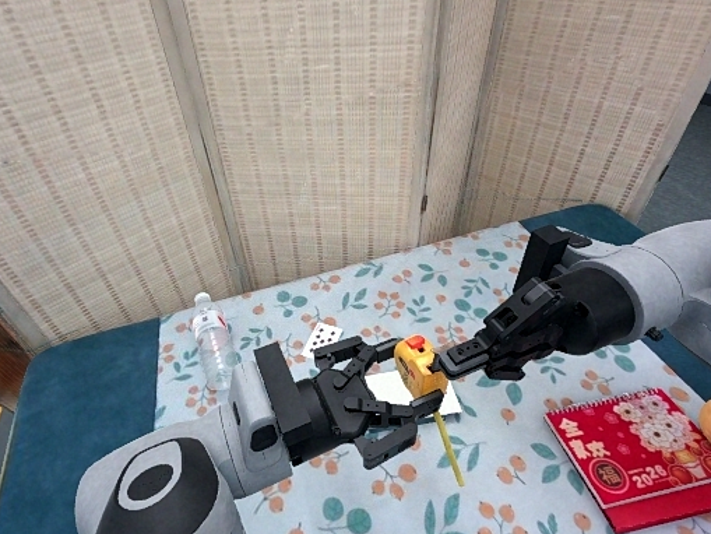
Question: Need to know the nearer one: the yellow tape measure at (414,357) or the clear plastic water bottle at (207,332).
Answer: the yellow tape measure

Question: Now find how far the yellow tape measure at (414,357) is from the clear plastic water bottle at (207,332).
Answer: about 466 mm

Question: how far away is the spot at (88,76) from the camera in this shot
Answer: about 661 mm

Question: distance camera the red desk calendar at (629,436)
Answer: about 656 mm

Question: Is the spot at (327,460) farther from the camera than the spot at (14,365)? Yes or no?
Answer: no

